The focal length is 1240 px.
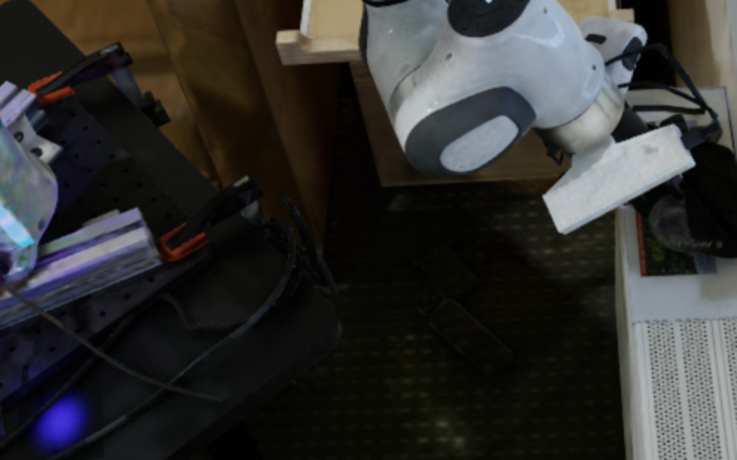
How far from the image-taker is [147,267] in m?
1.137

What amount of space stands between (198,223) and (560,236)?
3.219ft

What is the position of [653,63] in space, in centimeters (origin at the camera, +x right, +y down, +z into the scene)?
(51.3, -30.2, 220.0)

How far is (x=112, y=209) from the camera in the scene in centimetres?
119.1

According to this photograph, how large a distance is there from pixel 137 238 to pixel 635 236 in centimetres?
49.0

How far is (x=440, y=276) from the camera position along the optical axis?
1978 millimetres

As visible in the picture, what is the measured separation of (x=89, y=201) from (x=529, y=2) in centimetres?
47.9

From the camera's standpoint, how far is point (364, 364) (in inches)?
75.92

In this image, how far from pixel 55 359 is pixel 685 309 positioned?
58.2 cm

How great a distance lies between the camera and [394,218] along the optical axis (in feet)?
6.841

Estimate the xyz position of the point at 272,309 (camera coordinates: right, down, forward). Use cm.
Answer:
(-8.3, 6.9, 110.1)

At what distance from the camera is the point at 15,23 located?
1389mm

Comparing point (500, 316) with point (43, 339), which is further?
point (500, 316)

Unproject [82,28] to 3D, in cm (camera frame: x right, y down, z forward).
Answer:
(-39.7, -28.2, 178.2)

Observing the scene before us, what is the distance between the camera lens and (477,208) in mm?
2069

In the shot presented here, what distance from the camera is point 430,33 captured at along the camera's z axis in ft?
3.449

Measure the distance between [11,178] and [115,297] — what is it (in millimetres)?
137

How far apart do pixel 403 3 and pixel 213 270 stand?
299 millimetres

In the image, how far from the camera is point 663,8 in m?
2.170
